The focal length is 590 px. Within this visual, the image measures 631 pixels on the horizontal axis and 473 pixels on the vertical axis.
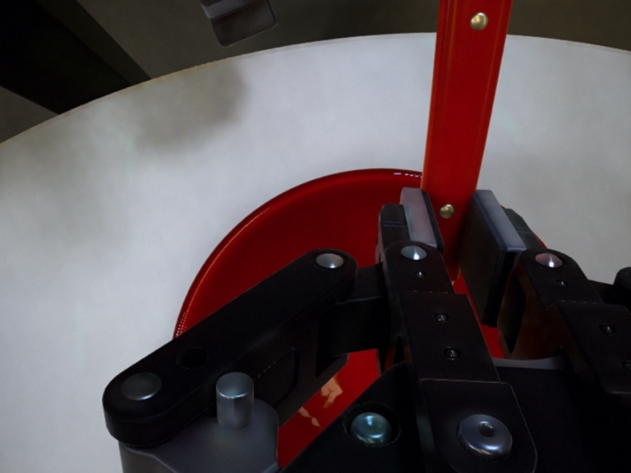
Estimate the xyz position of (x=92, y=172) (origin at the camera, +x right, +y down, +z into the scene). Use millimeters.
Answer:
(-105, -30, 276)

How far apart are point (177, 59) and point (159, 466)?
98.4 centimetres

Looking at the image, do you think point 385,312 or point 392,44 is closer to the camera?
point 385,312

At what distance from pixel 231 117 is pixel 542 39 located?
0.504ft

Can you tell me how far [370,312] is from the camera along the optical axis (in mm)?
120

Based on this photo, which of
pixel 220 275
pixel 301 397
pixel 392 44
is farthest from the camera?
pixel 392 44

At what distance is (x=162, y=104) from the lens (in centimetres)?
27.7

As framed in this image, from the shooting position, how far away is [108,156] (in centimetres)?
27.6

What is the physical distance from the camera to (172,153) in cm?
27.7

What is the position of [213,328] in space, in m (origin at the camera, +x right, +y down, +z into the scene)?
(-0.017, 0.015, 0.098)

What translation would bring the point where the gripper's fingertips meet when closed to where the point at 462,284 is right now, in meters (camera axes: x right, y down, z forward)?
(0.031, 0.027, 0.098)

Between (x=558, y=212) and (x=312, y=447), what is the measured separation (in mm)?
237

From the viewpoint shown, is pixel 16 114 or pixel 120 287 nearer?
pixel 120 287

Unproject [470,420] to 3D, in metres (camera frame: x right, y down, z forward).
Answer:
(0.019, 0.023, 0.072)

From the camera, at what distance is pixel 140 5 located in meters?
0.982

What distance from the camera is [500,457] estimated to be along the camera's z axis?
0.069m

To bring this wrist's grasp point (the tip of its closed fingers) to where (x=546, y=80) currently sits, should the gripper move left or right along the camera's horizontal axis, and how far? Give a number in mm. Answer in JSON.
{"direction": "right", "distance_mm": 75}

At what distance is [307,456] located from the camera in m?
0.079

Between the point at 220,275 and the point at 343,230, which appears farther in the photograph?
the point at 343,230

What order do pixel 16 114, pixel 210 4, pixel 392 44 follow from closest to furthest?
pixel 210 4
pixel 392 44
pixel 16 114

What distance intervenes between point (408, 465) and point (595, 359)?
0.114ft

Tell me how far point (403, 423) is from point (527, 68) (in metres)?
0.242

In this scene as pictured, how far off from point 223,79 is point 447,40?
0.519ft

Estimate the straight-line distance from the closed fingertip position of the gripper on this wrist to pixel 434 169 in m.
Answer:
0.019

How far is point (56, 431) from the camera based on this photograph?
0.276 meters

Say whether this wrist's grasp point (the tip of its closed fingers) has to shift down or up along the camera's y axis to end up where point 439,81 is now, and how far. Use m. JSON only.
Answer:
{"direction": "up", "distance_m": 0.033}

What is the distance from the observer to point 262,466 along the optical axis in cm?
8.1
